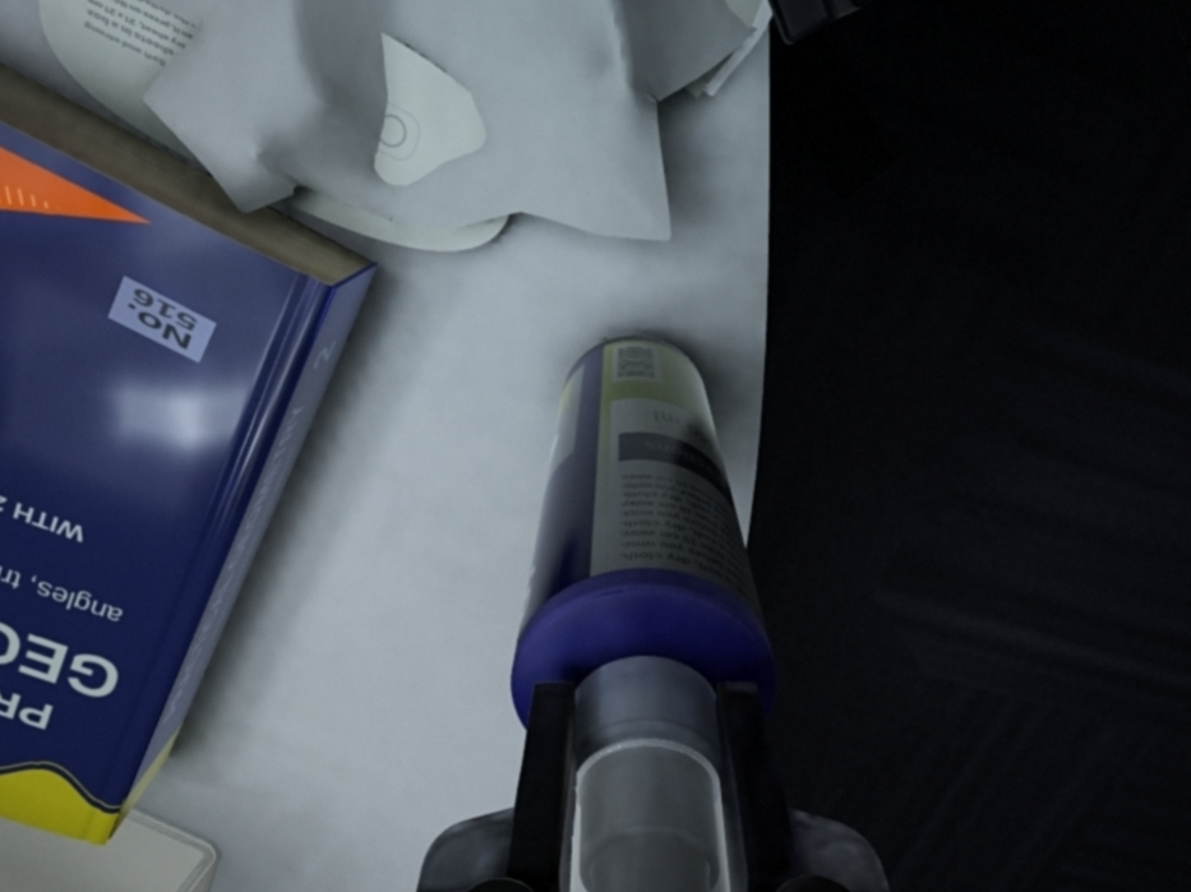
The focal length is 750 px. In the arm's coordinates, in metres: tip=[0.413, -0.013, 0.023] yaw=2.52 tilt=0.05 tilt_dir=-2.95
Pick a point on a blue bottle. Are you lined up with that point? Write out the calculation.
Blue bottle: pixel (598, 579)
Going straight down, the gripper lands at: (643, 706)
Error right in the image: about -0.008 m
Error up in the image: about 0.023 m
Image right, in the arm's axes = (cos(yaw), sin(yaw)) = (cos(2.52), sin(2.52)) = (-0.813, 0.582)
Image up, in the arm's axes = (-sin(yaw), cos(yaw)) = (-0.582, -0.813)
Move = error right * image right + error up * image up = -0.008 * (-0.813, 0.582) + 0.023 * (-0.582, -0.813) = (-0.007, -0.023) m
New position = tip + move = (0.413, -0.013) + (-0.007, -0.023) = (0.406, -0.036) m
Length of the move = sqrt((-0.007)^2 + (-0.023)^2) = 0.024 m
Lined up (within 0.02 m)? 0.024 >= 0.02, so no
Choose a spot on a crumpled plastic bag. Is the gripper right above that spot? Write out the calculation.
Crumpled plastic bag: pixel (540, 36)
Going straight down, the gripper lands at: (643, 706)
Error right in the image: about -0.022 m
Error up in the image: about 0.122 m
Image right, in the arm's axes = (cos(yaw), sin(yaw)) = (cos(2.52), sin(2.52)) = (-0.813, 0.582)
Image up, in the arm's axes = (-sin(yaw), cos(yaw)) = (-0.582, -0.813)
Move = error right * image right + error up * image up = -0.022 * (-0.813, 0.582) + 0.122 * (-0.582, -0.813) = (-0.053, -0.112) m
New position = tip + move = (0.413, -0.013) + (-0.053, -0.112) = (0.360, -0.125) m
Length of the move = sqrt((-0.053)^2 + (-0.112)^2) = 0.124 m
Lined up (within 0.02 m)? 0.124 >= 0.02, so no
